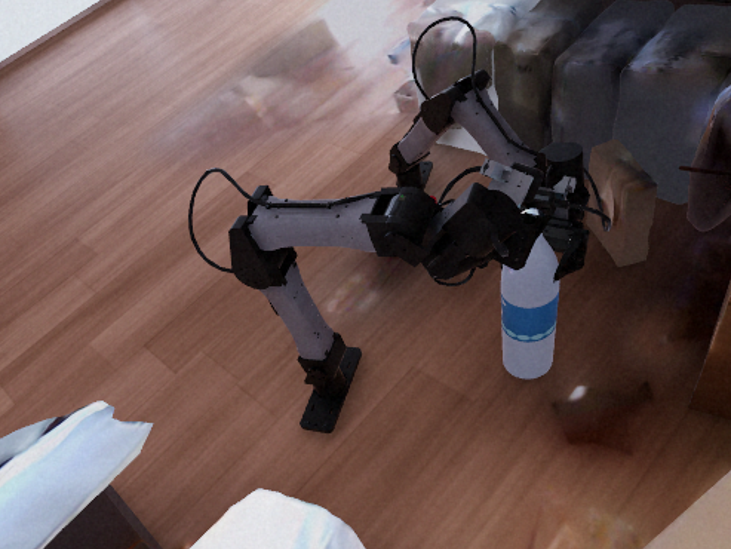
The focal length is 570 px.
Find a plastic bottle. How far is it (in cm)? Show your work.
Location: (527, 290)
Edges: (501, 305), (557, 305)
Size in the image = 557 - 501 = 56 px
Physical size: about 8.8 cm
Distance = focal length * physical size / size in the image = 570 * 8.8 / 56 = 89.6 cm
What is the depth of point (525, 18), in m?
1.275
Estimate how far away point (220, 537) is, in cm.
69.9
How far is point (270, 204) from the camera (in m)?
0.777
